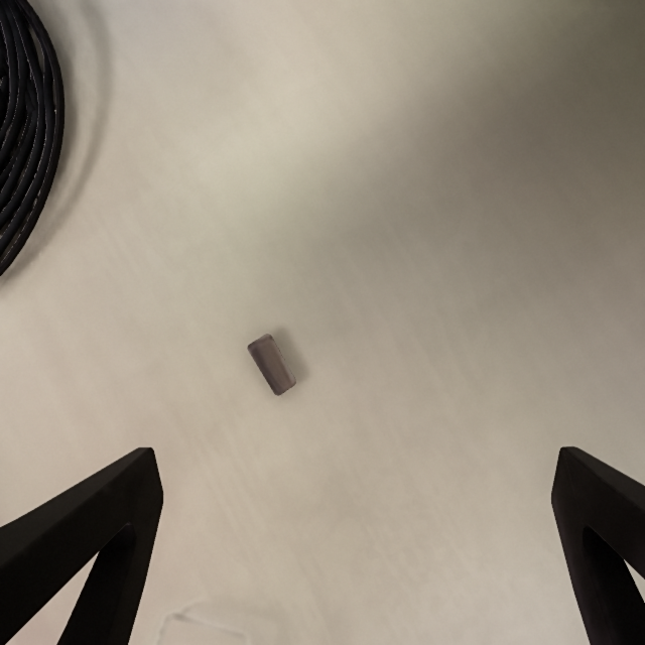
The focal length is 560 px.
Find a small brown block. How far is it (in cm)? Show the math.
Location: (284, 379)
Endpoints: (257, 339), (287, 389)
Apparent span = √((287 − 257)² + (389 − 339)²) = 58 px
Real span ≈ 2.0 cm
Depth = focal length × real span / apparent span = 560 × 2.0 / 58 = 19.3 cm
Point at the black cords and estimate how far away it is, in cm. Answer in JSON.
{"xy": [60, 97], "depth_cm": 20.0}
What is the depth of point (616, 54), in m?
0.20
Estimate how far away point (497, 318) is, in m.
0.19
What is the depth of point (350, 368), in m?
0.19
